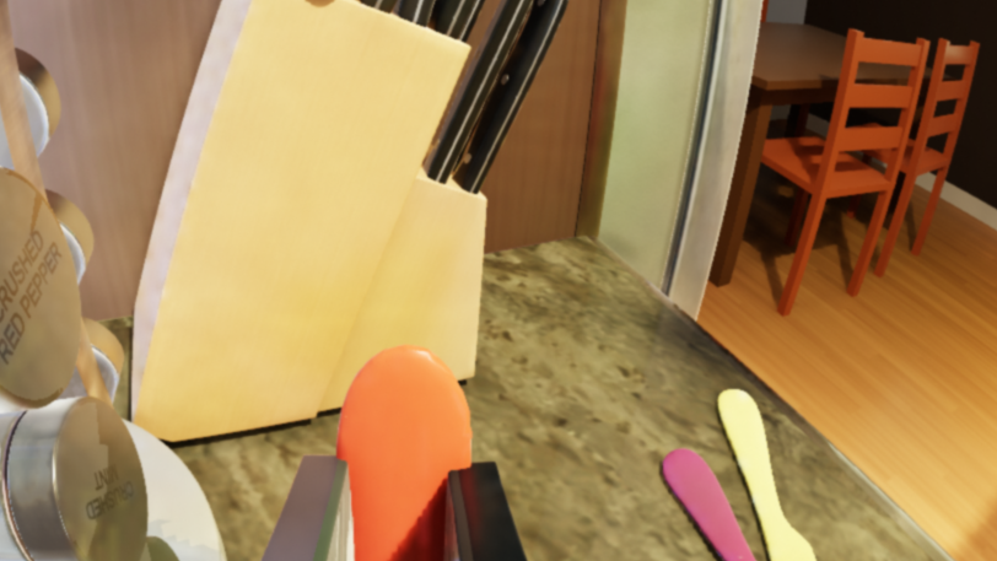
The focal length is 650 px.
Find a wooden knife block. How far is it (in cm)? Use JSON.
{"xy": [290, 141], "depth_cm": 24.4}
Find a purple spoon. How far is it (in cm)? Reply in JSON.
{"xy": [705, 513], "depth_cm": 25.5}
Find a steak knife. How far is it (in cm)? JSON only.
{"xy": [490, 50], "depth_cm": 26.0}
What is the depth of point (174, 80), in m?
0.340
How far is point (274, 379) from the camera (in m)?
0.294
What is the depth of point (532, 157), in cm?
44.7
